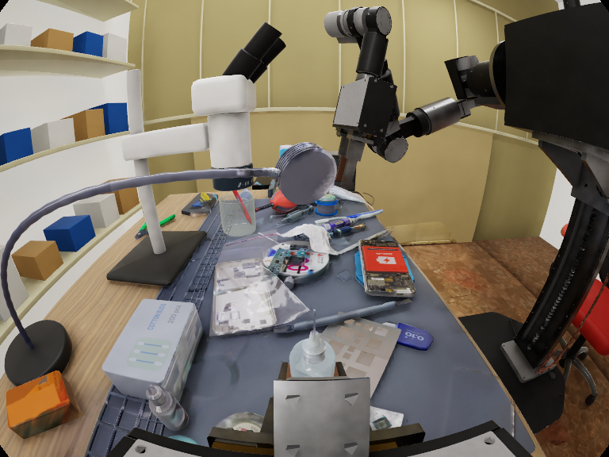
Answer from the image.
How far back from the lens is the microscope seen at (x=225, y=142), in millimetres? Its depth is about 315 mm.
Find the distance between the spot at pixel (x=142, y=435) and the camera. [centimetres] It's about 6 cm away.
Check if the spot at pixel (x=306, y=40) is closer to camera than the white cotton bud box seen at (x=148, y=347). no
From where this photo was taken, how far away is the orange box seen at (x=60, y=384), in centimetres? Around 14 cm.
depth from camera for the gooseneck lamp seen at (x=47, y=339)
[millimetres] Roughly 186 mm from the viewpoint.
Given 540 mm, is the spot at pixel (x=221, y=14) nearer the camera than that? no
